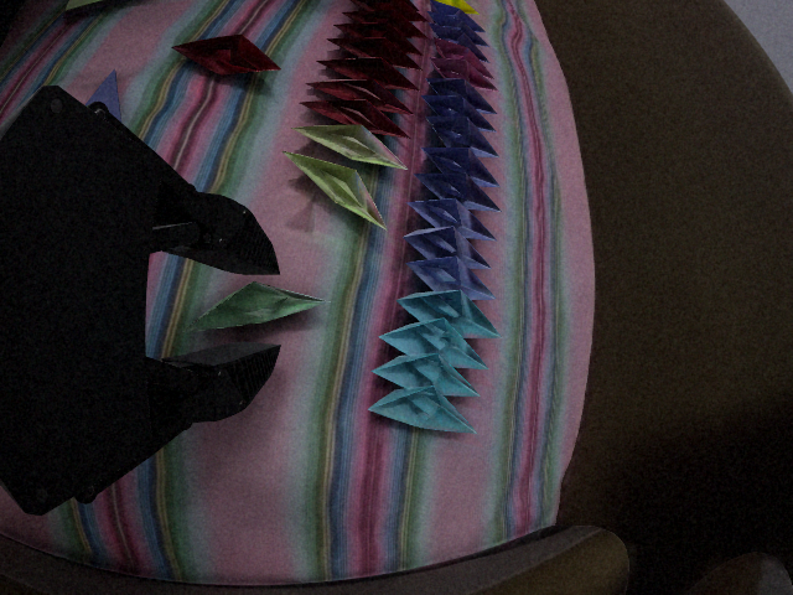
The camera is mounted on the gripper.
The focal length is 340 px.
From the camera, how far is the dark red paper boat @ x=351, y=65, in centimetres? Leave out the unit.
25.8
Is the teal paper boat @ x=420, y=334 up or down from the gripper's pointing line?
down
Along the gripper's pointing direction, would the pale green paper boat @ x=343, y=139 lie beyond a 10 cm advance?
no
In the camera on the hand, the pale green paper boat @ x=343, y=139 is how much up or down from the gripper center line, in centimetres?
up: 12.5
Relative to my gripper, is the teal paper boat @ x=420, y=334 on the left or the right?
right
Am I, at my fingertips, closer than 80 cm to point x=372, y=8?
yes
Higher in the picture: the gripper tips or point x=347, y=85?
point x=347, y=85
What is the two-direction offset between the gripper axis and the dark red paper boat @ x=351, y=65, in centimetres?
right: 2.7 / up: 21.7
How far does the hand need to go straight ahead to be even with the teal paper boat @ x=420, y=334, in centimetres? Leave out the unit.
7.4
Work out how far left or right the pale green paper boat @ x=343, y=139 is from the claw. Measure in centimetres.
right: 3.0
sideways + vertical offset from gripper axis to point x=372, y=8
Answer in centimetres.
right: 3.8 / up: 32.8
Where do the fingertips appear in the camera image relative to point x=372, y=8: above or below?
below
